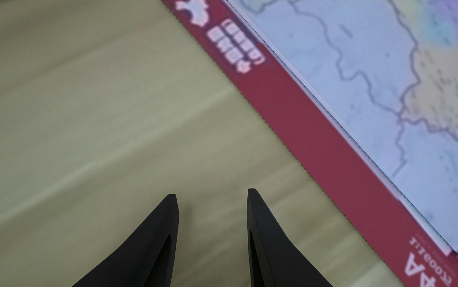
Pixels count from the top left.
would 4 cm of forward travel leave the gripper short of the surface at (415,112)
Yes
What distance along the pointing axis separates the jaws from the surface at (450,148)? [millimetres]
Roughly 52 mm.
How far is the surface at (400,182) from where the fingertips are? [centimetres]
The surface at (400,182) is 12.5 cm away.
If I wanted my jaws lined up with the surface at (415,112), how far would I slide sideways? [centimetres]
12.5 cm right or so.
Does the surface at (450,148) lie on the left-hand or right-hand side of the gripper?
right
